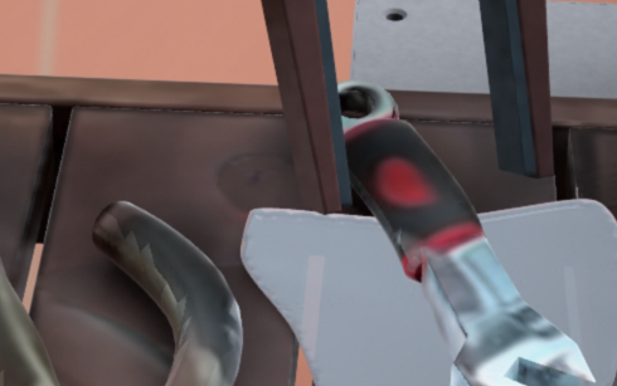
Question: Any idea how far the surface at 44,367 is from the surface at 242,237? Answer in mm.
Answer: 92 mm

Question: Give me the depth of the surface at 175,50. Answer in mm.
Answer: 2210 mm

Question: How far off is the pliers near 18,352 from whoever took this picture? Answer in mm.
Answer: 652 mm

Question: Work out how far the surface at 154,32 is from the camera's viewpoint. Answer in mm.
Answer: 2233 mm

Question: Depth estimate for the surface at 242,237, please. Answer in mm.
Answer: 727 mm

Question: Estimate how far from the lens the surface at 81,18 is. Answer in mm.
Answer: 2248 mm

Question: Need depth of the surface at 44,367 from the camera. Answer in mm.
Answer: 650 mm

